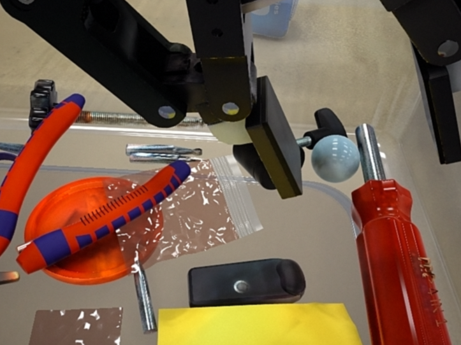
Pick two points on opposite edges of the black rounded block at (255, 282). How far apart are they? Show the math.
True size ≈ 4.9 cm
Opposite edges: (187, 285), (305, 280)
Apparent size = √((305 − 187)² + (285 − 280)²) = 118 px
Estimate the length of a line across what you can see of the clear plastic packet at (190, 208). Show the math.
True size ≈ 6.8 cm
Opposite edges: (116, 234), (247, 189)
Apparent size = √((247 − 116)² + (234 − 189)²) = 139 px
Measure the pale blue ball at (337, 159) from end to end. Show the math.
True size ≈ 2.5 cm
Opposite edges: (310, 159), (360, 159)
Apparent size = 360 − 310 = 50 px
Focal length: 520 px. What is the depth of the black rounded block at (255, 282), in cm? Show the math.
Distance from the camera = focal length × true size / apparent size = 520 × 4.9 / 118 = 21.6 cm
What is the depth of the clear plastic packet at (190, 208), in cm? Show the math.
Distance from the camera = focal length × true size / apparent size = 520 × 6.8 / 139 = 25.4 cm
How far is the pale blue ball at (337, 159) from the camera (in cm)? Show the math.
Distance from the camera = focal length × true size / apparent size = 520 × 2.5 / 50 = 26.0 cm
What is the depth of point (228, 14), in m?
0.121
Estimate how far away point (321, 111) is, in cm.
28.9
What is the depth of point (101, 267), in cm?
22.6
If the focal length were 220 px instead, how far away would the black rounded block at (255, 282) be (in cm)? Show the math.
Distance from the camera = focal length × true size / apparent size = 220 × 4.9 / 118 = 9.1 cm
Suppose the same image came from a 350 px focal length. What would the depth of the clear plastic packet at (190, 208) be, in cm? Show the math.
Distance from the camera = focal length × true size / apparent size = 350 × 6.8 / 139 = 17.1 cm
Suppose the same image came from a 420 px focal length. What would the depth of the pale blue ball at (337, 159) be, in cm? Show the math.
Distance from the camera = focal length × true size / apparent size = 420 × 2.5 / 50 = 21.0 cm
